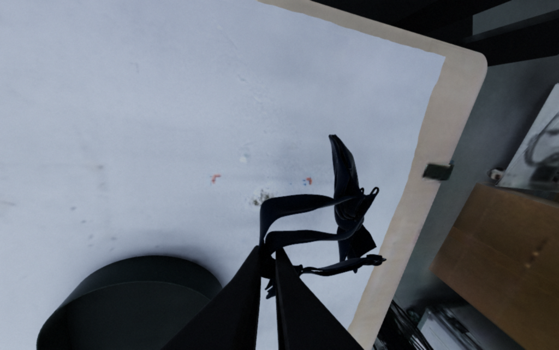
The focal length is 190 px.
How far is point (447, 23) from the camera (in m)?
0.385
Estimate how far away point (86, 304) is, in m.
0.186
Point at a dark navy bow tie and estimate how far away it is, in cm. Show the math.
Pixel: (351, 231)
Endpoints: (259, 228), (378, 193)
Span in pixels = sqrt((378 - 259)**2 + (228 - 193)**2) = 124 px
True span ~ 6.0 cm
Distance = focal length * true span / span in pixels = 190 * 6.0 / 124 = 9.2 cm
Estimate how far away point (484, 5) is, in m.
0.326
